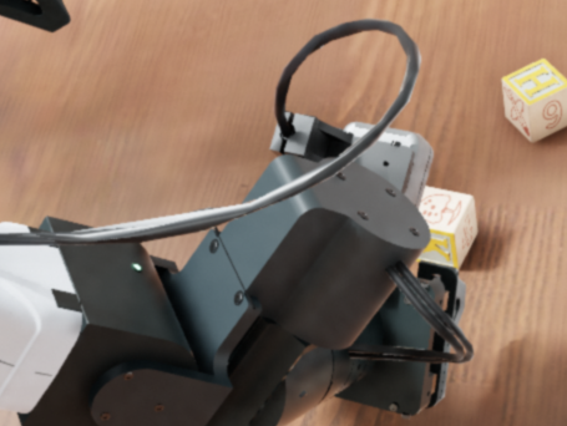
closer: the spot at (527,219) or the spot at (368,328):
The spot at (368,328).
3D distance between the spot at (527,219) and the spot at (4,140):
33 centimeters.
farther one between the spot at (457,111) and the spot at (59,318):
The spot at (457,111).
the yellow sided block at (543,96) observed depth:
109 centimeters.
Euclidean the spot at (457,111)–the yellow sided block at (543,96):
6 centimeters.
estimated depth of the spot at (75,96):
120 centimeters.
